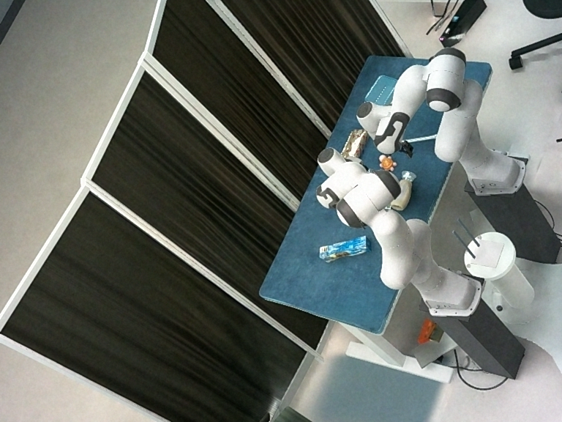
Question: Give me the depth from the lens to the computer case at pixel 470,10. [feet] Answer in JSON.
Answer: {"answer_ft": 16.3}

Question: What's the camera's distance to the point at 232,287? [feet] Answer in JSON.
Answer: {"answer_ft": 13.0}

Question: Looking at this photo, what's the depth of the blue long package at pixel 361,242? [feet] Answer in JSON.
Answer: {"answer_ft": 12.4}

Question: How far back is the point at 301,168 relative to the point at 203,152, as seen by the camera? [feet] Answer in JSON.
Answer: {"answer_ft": 1.9}

